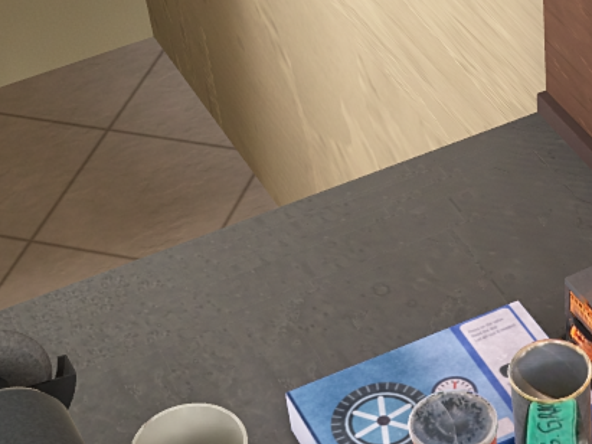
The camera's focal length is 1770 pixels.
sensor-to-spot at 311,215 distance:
1.87 m
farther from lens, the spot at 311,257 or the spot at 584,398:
The spot at 311,257
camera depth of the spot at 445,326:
1.72 m
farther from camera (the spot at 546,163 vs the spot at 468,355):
The spot at 546,163
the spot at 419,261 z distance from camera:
1.80 m
